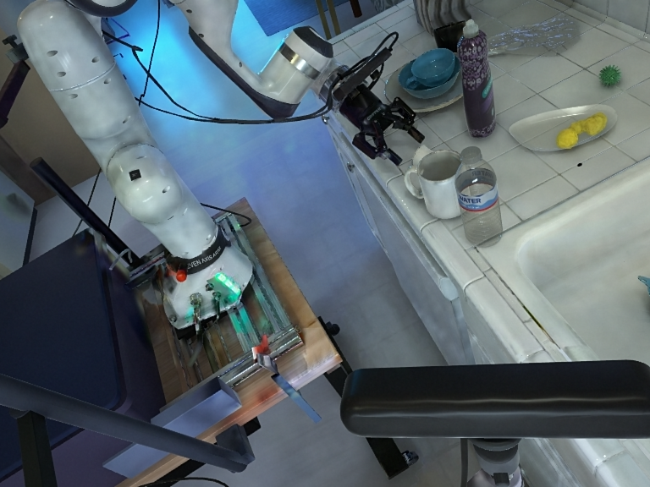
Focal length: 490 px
Taking depth into account, what's the distance between the spot at (282, 334) and the small blue container @ (436, 61)? Give it in cm. Reply in plain English.
Answer: Estimated: 74 centimetres.
Taking depth into account, what's the distance between the clear water bottle @ (480, 226) and the purple soap bottle @ (476, 102)? Give it in cm. Reply in plain English.
Answer: Estimated: 28 centimetres.
Taking depth into account, what's the distance between the spot at (258, 178) and the spot at (610, 282)? Give it in cm. Reply in plain English.
Answer: Estimated: 206 centimetres.
Taking depth into account, what's the distance between the spot at (333, 413) and the spot at (399, 442)? Give it in cm. Reply in plain English.
Answer: Estimated: 26 centimetres.
Taking depth into account, what's the distance between the spot at (267, 449) and the spot at (201, 251)? Give it in cm. Reply in plain English.
Answer: Estimated: 103 centimetres.
Quick one: depth of the small blue container @ (436, 61)? Give it in cm. Reply in plain English.
Answer: Maybe 119 centimetres.
What is the depth value of the clear water bottle @ (480, 226)? Give it in cm. Reply in plain English.
Answer: 81 centimetres from the camera.
Determine whether the spot at (610, 282) is located at a distance greater than 70 centimetres from the camera. Reply YES or NO.
Answer: YES
